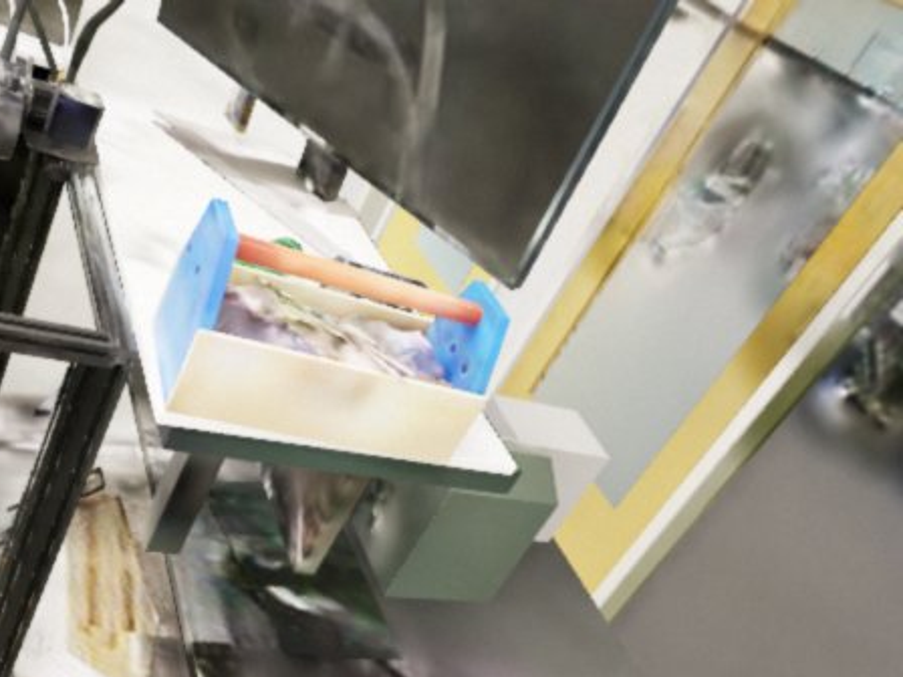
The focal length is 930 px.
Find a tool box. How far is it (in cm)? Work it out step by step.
Pixel: (414, 391)
Edge pixels: (161, 295), (483, 395)
Size in the image = √((483 − 161)² + (395 − 295)²) = 337 px
True size ≈ 26.2 cm
Depth = focal length × true size / size in the image = 930 × 26.2 / 337 = 72.3 cm
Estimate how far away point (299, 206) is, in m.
1.090
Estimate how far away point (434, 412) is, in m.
0.728
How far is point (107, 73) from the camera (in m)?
1.170
